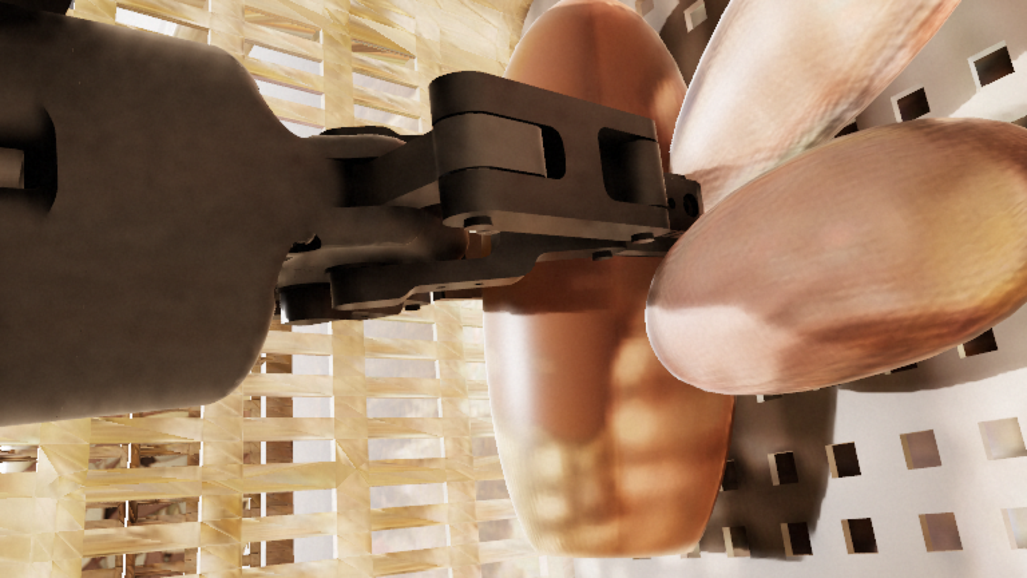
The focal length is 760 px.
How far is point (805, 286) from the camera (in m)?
0.162
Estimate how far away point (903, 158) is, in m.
0.153
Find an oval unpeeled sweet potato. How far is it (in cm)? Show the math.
Pixel: (853, 250)
Opposite edges: (812, 147), (878, 374)
Size in pixels = sqrt((878 - 812)^2 + (374 - 147)^2) = 236 px
Physical size ≈ 5.2 cm
Depth = focal length * physical size / size in pixels = 760 * 5.2 / 236 = 16.7 cm
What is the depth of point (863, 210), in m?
0.155
